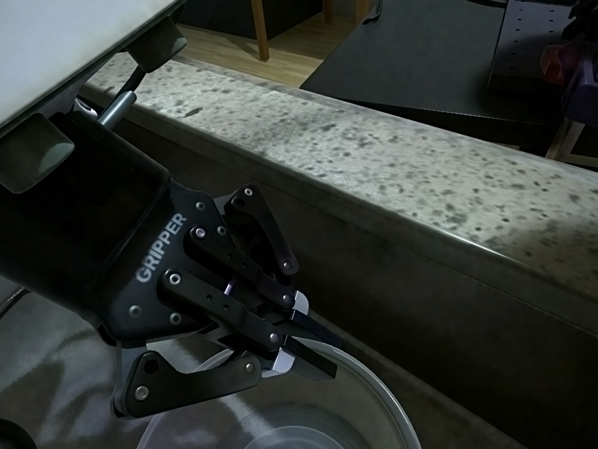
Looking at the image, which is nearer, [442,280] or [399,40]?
[442,280]

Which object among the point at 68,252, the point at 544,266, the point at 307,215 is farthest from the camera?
the point at 307,215

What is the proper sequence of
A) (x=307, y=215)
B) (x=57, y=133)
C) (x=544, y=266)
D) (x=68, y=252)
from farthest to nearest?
(x=307, y=215) > (x=544, y=266) > (x=68, y=252) > (x=57, y=133)

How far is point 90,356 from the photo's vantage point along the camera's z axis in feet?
1.047

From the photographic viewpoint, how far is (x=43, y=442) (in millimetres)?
277

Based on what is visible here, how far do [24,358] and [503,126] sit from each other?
425 mm

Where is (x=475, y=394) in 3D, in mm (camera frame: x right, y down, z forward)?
(113, 109, 241)

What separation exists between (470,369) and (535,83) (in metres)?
0.206

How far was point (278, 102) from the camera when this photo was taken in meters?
0.279

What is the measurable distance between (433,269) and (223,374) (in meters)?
0.115

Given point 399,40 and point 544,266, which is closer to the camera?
point 544,266

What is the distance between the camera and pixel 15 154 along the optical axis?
8.4 cm

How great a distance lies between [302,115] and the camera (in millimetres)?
263

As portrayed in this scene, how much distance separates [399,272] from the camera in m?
0.214

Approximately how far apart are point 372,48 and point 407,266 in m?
0.244

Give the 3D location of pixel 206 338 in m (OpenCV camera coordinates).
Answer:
(-0.047, 0.059, 0.192)

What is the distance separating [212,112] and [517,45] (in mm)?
252

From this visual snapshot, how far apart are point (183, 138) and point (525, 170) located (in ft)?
0.732

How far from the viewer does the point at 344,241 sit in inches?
9.02

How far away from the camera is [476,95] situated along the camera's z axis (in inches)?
11.00

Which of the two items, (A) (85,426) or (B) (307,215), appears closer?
(B) (307,215)

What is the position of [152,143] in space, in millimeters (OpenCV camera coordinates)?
(-126, -69, 320)

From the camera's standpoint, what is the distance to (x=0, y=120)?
0.241 feet
